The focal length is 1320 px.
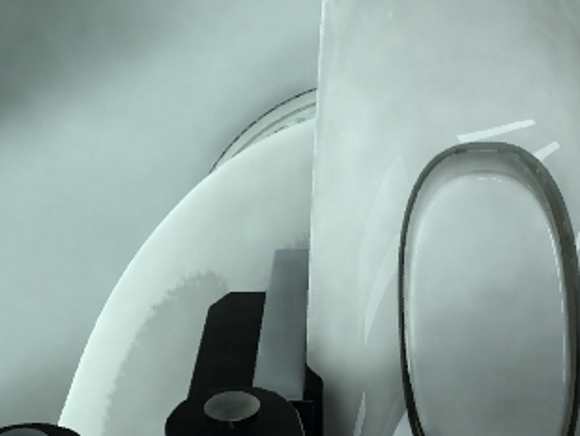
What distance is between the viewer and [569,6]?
0.455 ft

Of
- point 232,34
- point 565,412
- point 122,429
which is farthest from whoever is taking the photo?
point 232,34

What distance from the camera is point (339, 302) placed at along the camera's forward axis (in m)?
0.129

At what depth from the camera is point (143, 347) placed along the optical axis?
217 mm

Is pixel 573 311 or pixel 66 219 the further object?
pixel 66 219

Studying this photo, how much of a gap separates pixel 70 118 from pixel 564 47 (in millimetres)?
418

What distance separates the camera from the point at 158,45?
52.7cm

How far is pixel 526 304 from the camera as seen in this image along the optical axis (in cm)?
12.4

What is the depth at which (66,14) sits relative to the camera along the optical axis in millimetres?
525

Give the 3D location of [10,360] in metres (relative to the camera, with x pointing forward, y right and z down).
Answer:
(0.558, -0.116, 0.059)

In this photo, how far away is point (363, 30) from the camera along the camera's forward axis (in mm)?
138

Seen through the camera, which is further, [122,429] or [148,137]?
[148,137]

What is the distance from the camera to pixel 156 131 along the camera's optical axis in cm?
53.5

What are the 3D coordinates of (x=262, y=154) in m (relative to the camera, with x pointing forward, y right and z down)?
(0.291, -0.006, -0.014)

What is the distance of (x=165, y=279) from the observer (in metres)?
0.243

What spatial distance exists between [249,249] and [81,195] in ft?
1.065

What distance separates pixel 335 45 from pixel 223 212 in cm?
12.2

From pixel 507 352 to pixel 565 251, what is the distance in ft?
0.042

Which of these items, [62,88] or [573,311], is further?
[62,88]

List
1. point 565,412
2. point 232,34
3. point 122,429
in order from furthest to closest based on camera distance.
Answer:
1. point 232,34
2. point 122,429
3. point 565,412

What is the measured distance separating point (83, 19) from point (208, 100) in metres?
0.059

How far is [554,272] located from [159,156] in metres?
0.421

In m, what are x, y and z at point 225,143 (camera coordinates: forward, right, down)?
(0.535, -0.026, -0.030)
